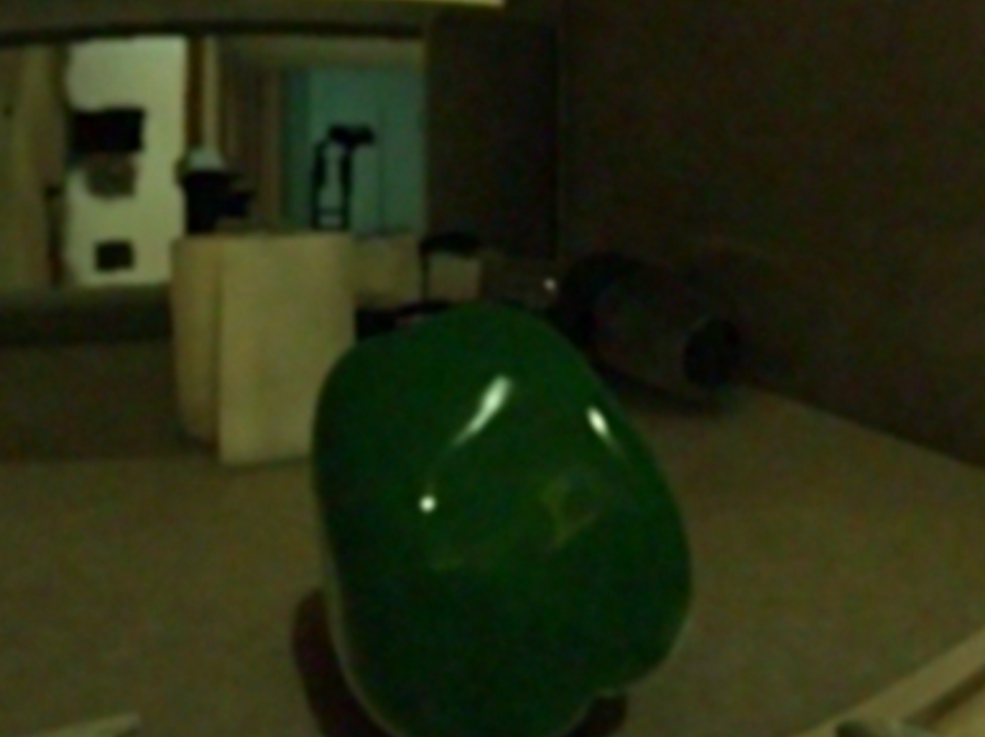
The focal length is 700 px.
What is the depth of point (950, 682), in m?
0.147
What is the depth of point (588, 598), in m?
0.108
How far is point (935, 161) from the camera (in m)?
0.283
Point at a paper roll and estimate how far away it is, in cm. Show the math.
Pixel: (287, 330)
Edges: (259, 232), (267, 461)
Size in pixels = sqrt((267 - 259)^2 + (461 - 232)^2) = 229 px
Real size: about 10.3 cm
Distance = focal length * real size / size in pixels = 700 * 10.3 / 229 = 31.5 cm
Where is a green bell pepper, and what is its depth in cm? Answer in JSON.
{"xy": [455, 513], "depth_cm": 10.4}
